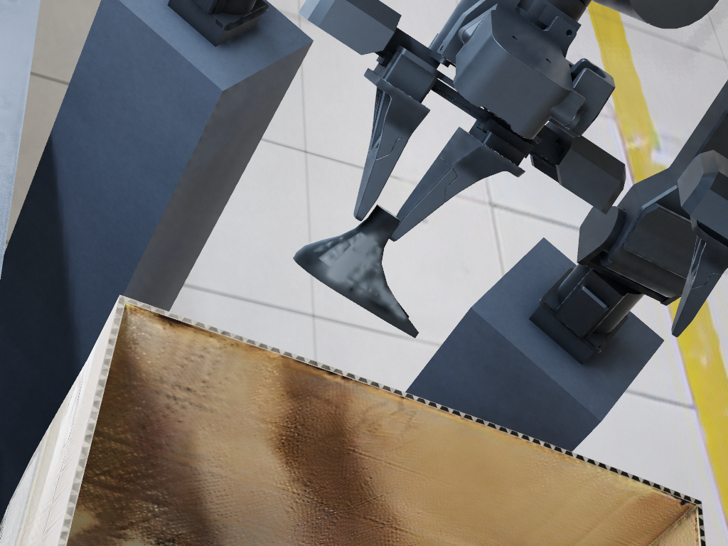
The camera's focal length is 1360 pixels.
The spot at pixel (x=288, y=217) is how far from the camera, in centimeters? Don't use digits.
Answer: Two hundred forty-four centimetres.
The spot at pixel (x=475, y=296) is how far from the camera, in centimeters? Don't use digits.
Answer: Two hundred fifty-three centimetres.
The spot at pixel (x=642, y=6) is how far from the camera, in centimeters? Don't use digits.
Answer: Sixty-one centimetres.
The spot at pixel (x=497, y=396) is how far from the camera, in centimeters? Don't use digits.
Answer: One hundred fifteen centimetres.
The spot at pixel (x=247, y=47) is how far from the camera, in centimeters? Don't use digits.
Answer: One hundred twenty-one centimetres.
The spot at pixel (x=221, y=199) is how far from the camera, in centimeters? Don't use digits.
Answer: One hundred thirty-nine centimetres.
